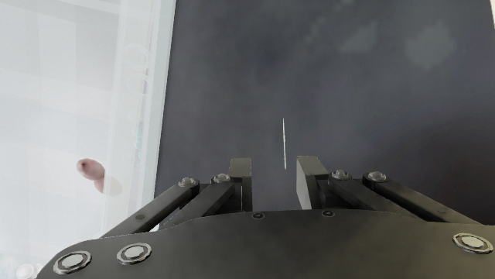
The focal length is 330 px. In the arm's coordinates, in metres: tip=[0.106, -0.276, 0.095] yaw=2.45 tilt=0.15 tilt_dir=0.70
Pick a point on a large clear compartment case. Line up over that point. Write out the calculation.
Large clear compartment case: at (148, 159)
Going straight down, the gripper lands at: (267, 105)
Gap right in the picture ≈ -0.070 m
Gap up in the picture ≈ -0.025 m
Picture right, in the arm's axes = (cos(yaw), sin(yaw)) = (cos(2.45), sin(2.45)) = (-0.770, 0.638)
Picture up, in the arm's axes = (-sin(yaw), cos(yaw)) = (-0.638, -0.770)
Move = gap right × picture right + gap up × picture up = -0.070 × (-0.770, 0.638) + (-0.025) × (-0.638, -0.770) = (0.070, -0.025) m
Target = tip + move = (0.106, -0.276) + (0.070, -0.025) = (0.176, -0.301) m
Length of the move = √(0.070² + (-0.025)²) = 0.074 m
Lined up before moving (within 0.02 m)? 0.074 ≥ 0.02, so no
